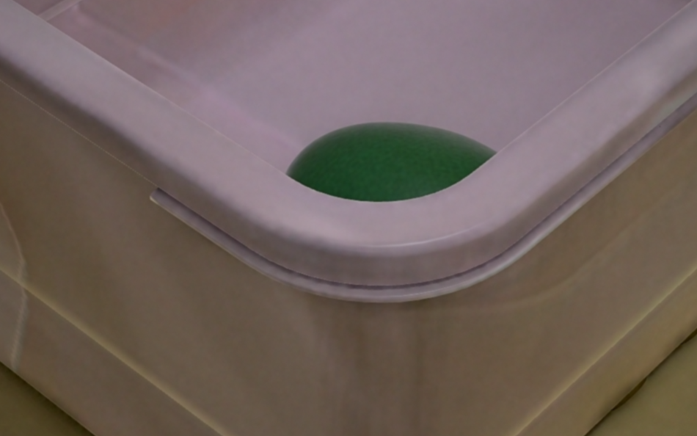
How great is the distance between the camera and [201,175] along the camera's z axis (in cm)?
28.7

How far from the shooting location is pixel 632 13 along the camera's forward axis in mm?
544

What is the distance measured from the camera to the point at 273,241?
281 millimetres

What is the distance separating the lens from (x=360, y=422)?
0.329 metres

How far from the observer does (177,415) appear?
0.391 m

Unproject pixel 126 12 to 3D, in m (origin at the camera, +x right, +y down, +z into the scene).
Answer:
(-0.060, -0.055, 0.492)

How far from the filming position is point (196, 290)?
338 mm

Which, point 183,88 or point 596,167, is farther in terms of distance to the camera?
point 183,88

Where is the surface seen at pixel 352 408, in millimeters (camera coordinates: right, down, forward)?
(1, 34, 326)

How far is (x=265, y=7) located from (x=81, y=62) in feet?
0.758

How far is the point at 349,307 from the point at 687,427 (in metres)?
0.158

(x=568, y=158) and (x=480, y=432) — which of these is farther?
(x=480, y=432)

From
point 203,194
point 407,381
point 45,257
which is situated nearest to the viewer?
point 203,194

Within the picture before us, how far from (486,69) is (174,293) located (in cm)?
20.1

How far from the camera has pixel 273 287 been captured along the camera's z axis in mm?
313

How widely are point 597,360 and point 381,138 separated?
0.230 feet

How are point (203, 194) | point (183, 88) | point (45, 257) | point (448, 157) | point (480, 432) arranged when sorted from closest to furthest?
point (203, 194)
point (480, 432)
point (45, 257)
point (448, 157)
point (183, 88)

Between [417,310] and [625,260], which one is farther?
[625,260]

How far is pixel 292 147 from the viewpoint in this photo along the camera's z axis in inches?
19.69

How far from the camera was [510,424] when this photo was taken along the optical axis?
36.9 centimetres

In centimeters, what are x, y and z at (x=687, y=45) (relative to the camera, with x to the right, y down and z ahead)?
(5.7, -2.9, 31.1)

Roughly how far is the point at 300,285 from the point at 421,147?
0.449 ft

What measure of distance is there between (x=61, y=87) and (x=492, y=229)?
0.250 ft
